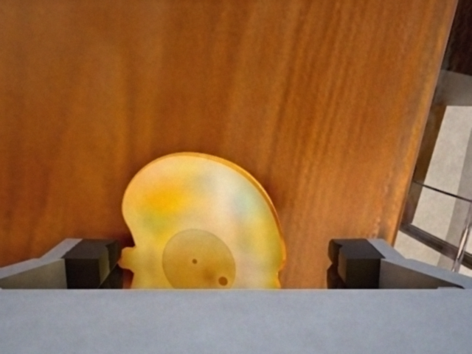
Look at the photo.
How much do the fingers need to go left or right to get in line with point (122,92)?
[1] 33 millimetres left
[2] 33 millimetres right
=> 1
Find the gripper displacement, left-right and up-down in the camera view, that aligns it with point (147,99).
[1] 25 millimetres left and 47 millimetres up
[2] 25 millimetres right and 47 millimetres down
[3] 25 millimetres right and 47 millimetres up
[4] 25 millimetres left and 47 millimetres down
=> 1
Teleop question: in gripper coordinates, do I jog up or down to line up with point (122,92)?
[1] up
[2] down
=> 1
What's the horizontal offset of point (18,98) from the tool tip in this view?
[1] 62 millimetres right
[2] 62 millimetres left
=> 2
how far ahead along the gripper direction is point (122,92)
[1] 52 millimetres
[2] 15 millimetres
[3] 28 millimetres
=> 2
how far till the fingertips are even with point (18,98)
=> 9 millimetres
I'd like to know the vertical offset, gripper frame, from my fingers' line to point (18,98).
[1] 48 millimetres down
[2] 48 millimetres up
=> 2
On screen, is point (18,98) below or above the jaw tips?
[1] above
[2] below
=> 1
